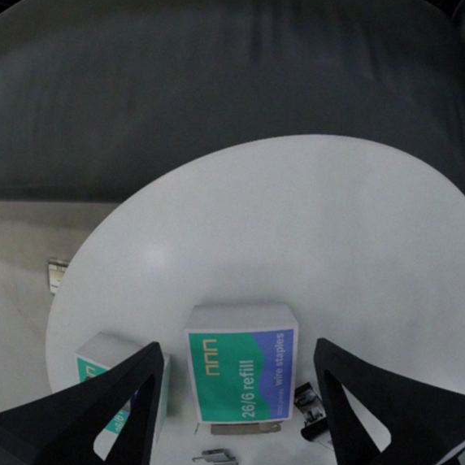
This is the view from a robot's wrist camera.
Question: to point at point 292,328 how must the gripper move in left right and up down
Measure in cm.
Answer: right by 2.5 cm, up by 0.6 cm

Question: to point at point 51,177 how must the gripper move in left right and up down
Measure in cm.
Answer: left by 23.7 cm, up by 7.9 cm

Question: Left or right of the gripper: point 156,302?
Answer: left

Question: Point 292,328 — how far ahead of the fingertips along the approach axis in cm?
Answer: 0.9 cm

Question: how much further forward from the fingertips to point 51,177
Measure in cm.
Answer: 17.4 cm

